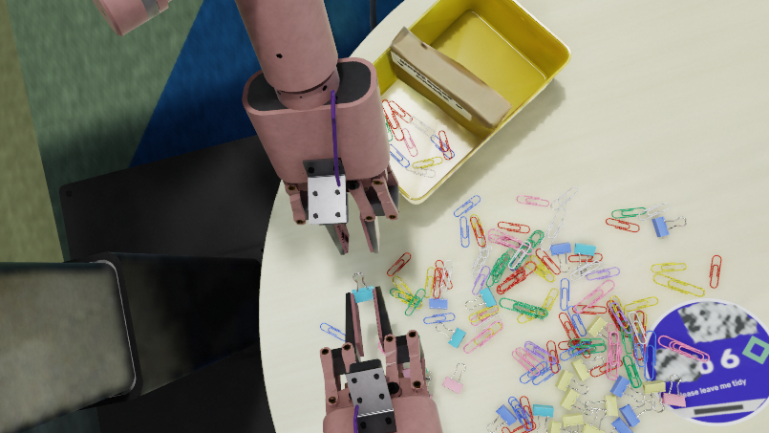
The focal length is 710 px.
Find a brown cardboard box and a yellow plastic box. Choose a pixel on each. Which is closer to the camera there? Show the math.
Brown cardboard box: pixel (429, 63), depth: about 66.6 cm
Yellow plastic box: pixel (477, 4), depth: about 75.3 cm
Depths: 66.6 < 75.3
Closer to the camera: brown cardboard box
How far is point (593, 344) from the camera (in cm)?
71.8
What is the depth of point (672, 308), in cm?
71.1
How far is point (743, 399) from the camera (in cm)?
69.1
